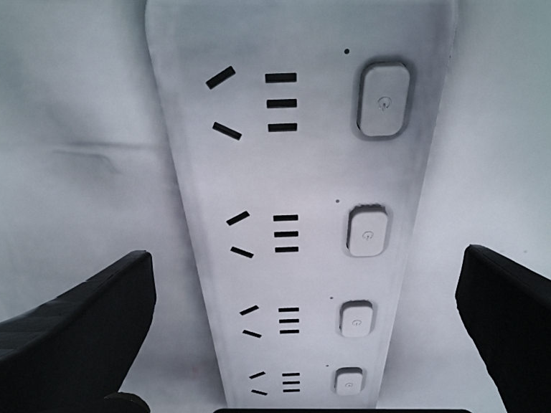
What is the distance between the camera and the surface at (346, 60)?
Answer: Maybe 91 millimeters.
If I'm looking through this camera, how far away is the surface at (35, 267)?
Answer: Somewhere near 166 millimeters.
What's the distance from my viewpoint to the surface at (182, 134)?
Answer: Around 102 millimeters.
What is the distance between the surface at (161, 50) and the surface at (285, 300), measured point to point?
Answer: That's roughly 89 millimeters.
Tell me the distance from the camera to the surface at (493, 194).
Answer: Roughly 146 millimeters from the viewpoint.
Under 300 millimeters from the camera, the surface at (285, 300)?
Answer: yes
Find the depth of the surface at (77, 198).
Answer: Close to 146 millimeters.
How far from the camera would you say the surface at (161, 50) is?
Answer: Around 91 millimeters.
